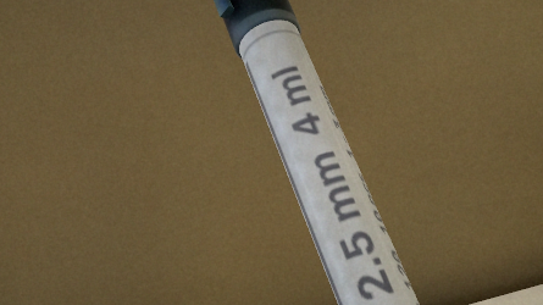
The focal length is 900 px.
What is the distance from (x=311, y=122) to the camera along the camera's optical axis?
0.691 feet

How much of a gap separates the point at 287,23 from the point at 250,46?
0.01m

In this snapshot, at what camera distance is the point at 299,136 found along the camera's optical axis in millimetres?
210

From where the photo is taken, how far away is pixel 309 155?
0.21m

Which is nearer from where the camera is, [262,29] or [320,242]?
[320,242]

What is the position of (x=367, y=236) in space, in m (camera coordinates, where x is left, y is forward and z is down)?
(-0.021, 0.195, 0.018)

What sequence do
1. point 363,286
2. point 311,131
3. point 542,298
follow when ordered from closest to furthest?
point 363,286 → point 311,131 → point 542,298

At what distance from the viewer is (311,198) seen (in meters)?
0.20

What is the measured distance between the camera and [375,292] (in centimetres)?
18.7

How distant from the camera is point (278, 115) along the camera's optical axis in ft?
0.71

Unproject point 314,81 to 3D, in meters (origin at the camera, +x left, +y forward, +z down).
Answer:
(-0.010, 0.219, -0.017)

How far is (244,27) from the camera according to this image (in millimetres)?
228

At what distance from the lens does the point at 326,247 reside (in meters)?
0.20

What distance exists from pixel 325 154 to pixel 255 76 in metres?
0.03

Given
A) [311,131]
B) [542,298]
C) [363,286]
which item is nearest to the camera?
[363,286]

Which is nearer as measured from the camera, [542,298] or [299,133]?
[299,133]

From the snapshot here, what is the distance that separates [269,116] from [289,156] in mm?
14

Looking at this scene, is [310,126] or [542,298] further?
[542,298]

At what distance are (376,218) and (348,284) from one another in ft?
0.06

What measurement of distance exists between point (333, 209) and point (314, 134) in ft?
0.07

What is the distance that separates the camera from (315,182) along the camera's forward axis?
8.00 inches

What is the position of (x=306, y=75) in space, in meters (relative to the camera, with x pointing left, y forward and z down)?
(-0.009, 0.219, -0.019)
